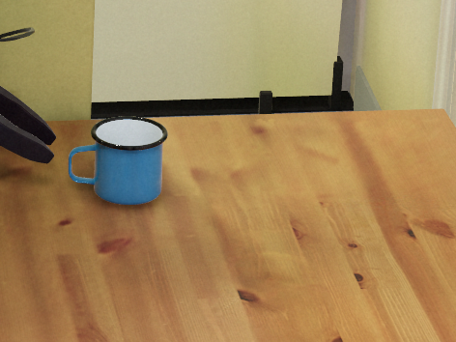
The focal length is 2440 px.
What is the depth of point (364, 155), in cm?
306.0
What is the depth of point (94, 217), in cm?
285.5
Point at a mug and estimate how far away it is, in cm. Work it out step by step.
Pixel: (128, 165)
Edge pixels: (69, 153), (162, 164)
Apparent size = √((162 - 69)² + (164 - 153)²) = 94 px
True size ≈ 11.0 cm
Depth = focal length × true size / apparent size = 2440 × 11.0 / 94 = 285.5 cm
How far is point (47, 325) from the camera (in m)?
2.614
